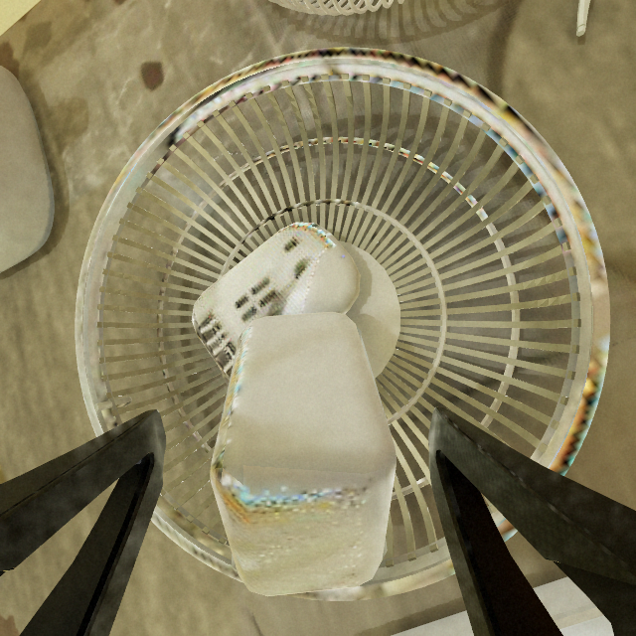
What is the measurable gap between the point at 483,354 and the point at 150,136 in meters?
0.183

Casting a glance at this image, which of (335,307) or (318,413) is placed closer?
(318,413)

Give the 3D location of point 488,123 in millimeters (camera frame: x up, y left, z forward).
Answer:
(72, -64, 119)

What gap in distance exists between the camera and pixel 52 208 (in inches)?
9.00

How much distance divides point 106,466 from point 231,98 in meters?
0.153

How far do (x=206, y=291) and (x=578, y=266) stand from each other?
0.161 m

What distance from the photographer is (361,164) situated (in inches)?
6.53

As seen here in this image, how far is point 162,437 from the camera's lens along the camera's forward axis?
97 mm

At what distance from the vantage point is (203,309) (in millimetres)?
170

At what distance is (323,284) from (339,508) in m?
0.096

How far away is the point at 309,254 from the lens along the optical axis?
0.157 meters

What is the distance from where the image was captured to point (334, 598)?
4.54 inches

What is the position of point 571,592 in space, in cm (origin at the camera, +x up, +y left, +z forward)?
(-11.0, -10.2, 12.8)

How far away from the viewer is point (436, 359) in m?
0.156

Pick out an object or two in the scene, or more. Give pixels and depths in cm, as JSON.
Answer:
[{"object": "white motor cover", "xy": [318, 447], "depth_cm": 8.5}]

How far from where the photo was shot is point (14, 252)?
0.714 ft

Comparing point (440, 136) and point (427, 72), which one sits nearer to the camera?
point (427, 72)

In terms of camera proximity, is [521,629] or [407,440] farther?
[407,440]
